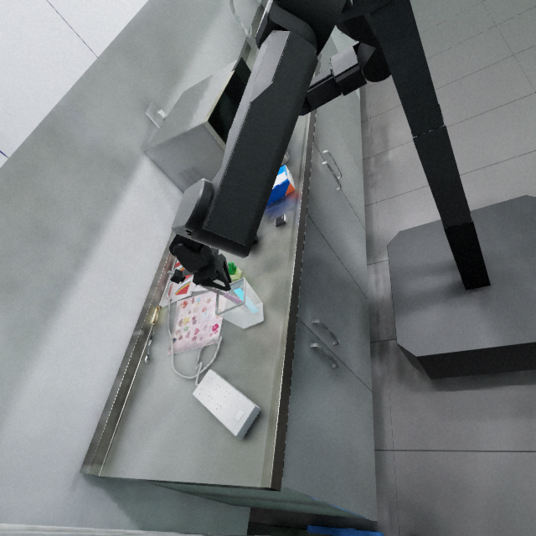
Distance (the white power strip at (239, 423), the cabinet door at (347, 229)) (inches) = 42.8
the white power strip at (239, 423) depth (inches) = 33.0
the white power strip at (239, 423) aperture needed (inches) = 3.2
